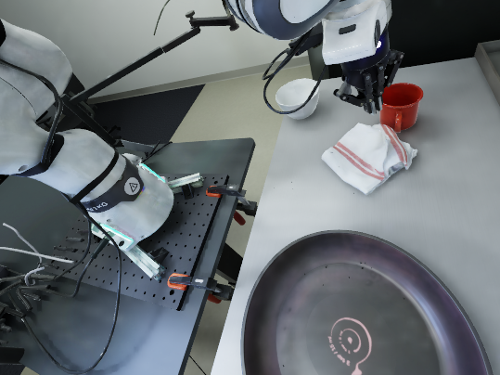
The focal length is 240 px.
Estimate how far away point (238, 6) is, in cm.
31.5
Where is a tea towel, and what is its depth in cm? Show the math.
Location: (370, 158)
Opposite edges: (345, 181), (394, 131)
Size in the image = sqrt((394 - 345)^2 + (181 - 131)^2) = 70 px
Actual size ≈ 16.0 cm
Distance = focal length * actual size / size in the image = 240 * 16.0 / 70 = 54.9 cm
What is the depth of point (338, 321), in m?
0.391
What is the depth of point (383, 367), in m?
0.340
